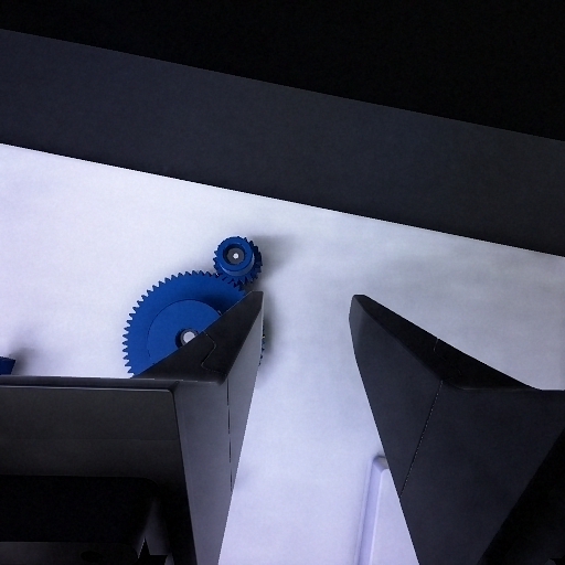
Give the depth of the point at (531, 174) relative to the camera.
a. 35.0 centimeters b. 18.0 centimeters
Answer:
b
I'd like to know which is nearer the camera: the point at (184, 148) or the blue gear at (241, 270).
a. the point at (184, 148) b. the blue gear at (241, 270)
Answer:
b
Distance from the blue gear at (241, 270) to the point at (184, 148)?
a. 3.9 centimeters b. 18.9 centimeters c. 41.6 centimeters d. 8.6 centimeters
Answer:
d
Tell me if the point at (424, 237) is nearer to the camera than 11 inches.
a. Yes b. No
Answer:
a
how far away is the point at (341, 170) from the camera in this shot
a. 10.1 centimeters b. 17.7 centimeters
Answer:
b
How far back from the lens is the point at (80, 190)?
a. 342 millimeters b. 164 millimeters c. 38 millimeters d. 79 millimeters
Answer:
b
